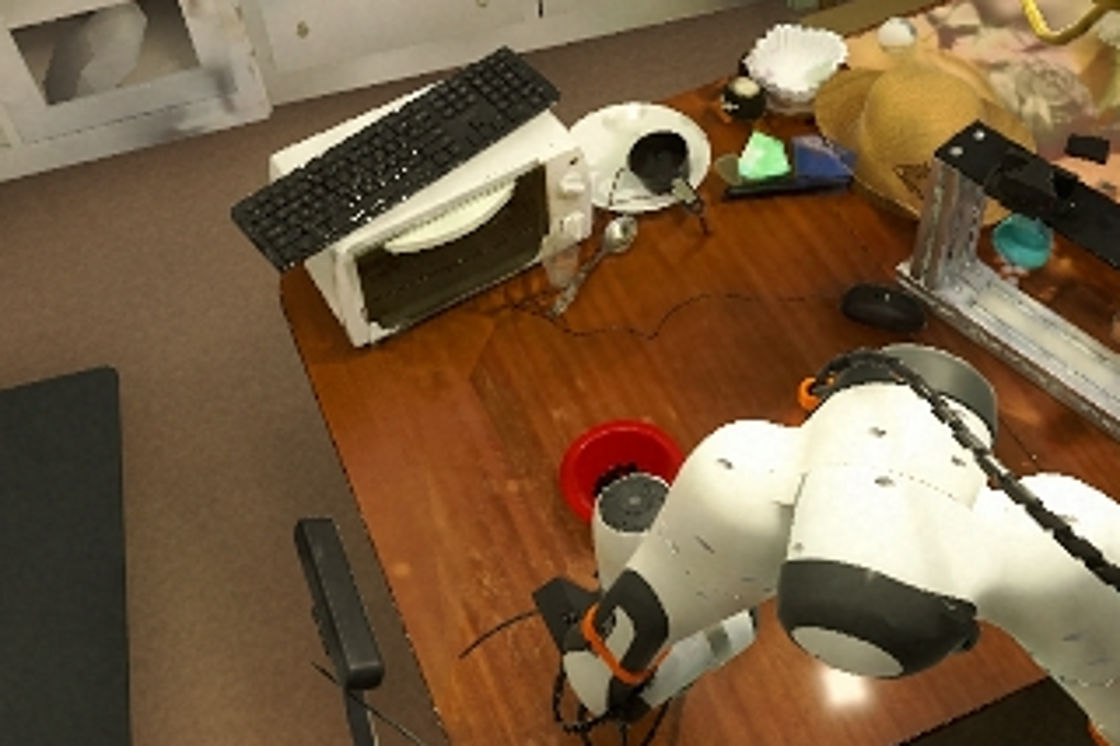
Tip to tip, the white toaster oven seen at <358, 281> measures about 0.39 metres.
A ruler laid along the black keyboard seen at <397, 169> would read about 0.45 metres.
